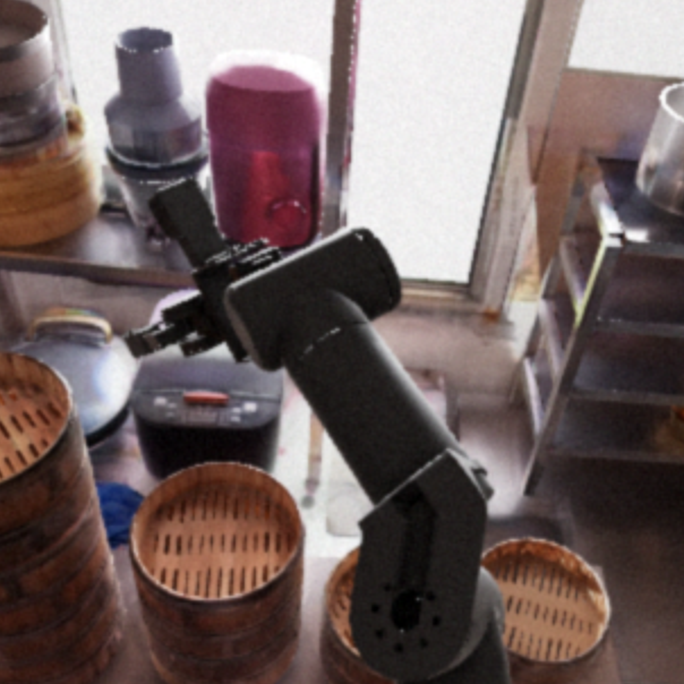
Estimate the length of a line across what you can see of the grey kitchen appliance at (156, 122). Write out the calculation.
Real size ≈ 31.5 cm
Edge pixels: (151, 253), (160, 29)
Size in pixels = sqrt((160 - 151)^2 + (253 - 29)^2) = 224 px
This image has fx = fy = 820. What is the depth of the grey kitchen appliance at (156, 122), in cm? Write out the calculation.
Depth = focal length * real size / size in pixels = 820 * 31.5 / 224 = 115.3 cm
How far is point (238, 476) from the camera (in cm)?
107.9
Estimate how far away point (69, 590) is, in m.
0.951
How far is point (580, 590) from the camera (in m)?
1.245
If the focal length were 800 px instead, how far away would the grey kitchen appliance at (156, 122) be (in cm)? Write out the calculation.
Depth = focal length * real size / size in pixels = 800 * 31.5 / 224 = 112.5 cm
